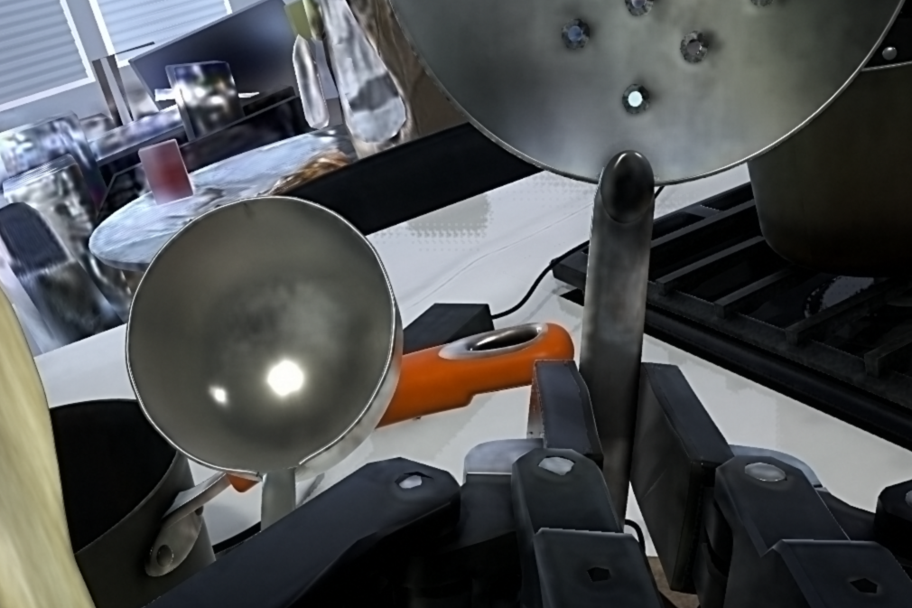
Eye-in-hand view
Question: How should I move, left or right, to get my gripper in line with the metal ladle at pixel (228, 385)?
Answer: To grasp the metal ladle at pixel (228, 385), the jaws have to slide left.

Question: Distance the end effector must still advance to draw even with the metal ladle at pixel (228, 385)?
Answer: The metal ladle at pixel (228, 385) lies ahead of the gripper tips, along the gripper axis, by 92 millimeters.

